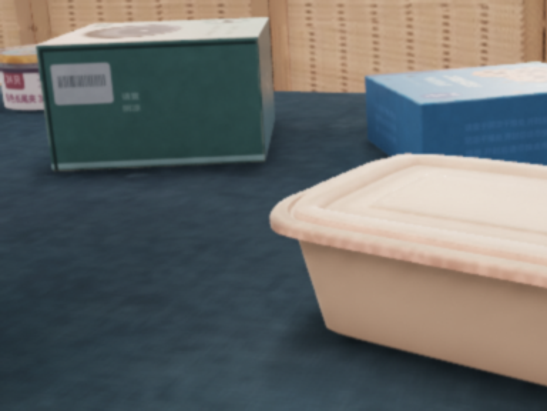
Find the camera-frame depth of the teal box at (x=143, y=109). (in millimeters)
644

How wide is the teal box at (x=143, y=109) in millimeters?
180

